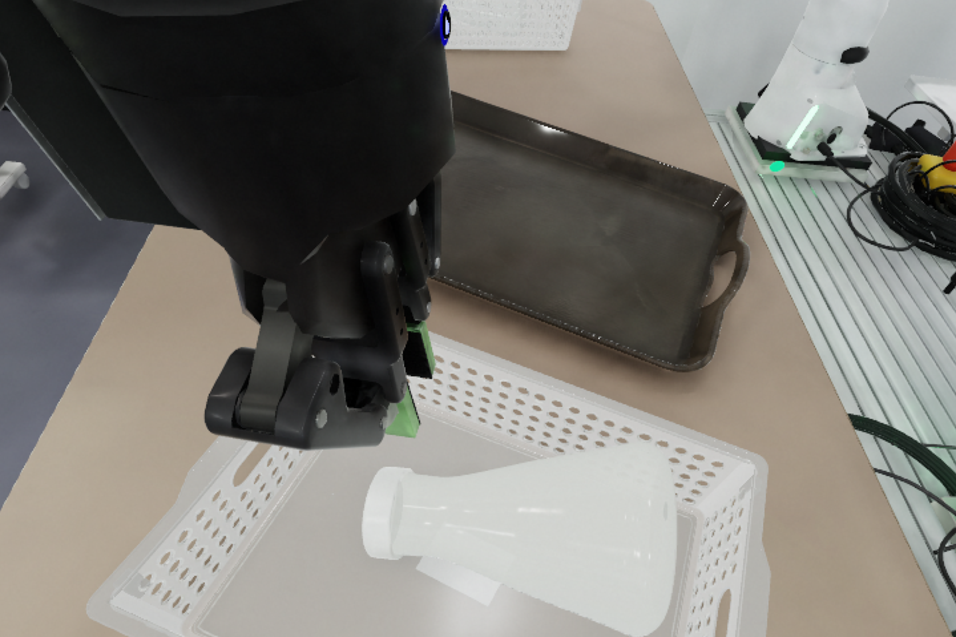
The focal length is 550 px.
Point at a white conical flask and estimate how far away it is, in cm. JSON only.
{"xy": [555, 532], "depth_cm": 27.7}
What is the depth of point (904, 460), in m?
0.632
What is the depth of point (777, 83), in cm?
93.1
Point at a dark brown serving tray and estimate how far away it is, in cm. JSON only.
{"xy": [575, 224], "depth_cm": 55.7}
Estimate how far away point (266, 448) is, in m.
0.373
